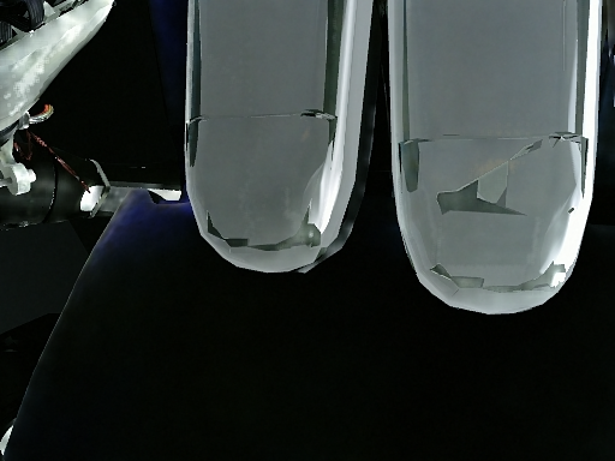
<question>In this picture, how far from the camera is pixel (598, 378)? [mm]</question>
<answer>69 mm.</answer>
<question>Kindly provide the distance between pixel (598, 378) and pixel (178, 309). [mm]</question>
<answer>49 mm.</answer>
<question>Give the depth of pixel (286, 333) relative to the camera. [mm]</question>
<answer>80 mm.</answer>
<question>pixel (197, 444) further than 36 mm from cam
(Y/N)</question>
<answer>Y.</answer>
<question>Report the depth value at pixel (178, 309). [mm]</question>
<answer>84 mm.</answer>
